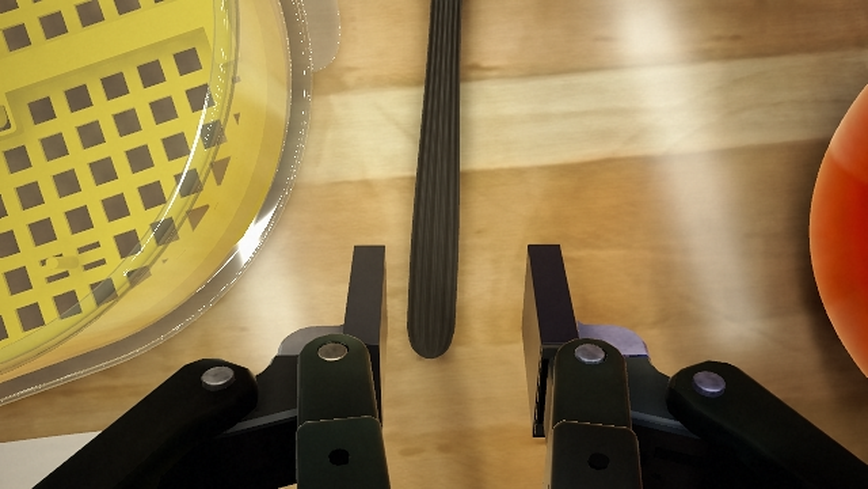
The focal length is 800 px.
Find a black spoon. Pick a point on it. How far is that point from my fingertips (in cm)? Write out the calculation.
Where the fingertips would meet: at (457, 283), depth ≈ 17.8 cm
Black spoon: at (442, 160), depth ≈ 23.5 cm
Ahead = object depth − fingertip depth = 23.5 − 17.8 = 5.7 cm
Right of the fingertips ≈ -0.3 cm
Down from the fingertips ≈ -3.3 cm
Distance = √(ahead² + right² + down²) = √(5.7² + (-0.3)² + (-3.3)²) = 6.6 cm
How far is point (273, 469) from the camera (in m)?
0.132
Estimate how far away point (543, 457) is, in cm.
24.1
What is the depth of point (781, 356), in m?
0.243
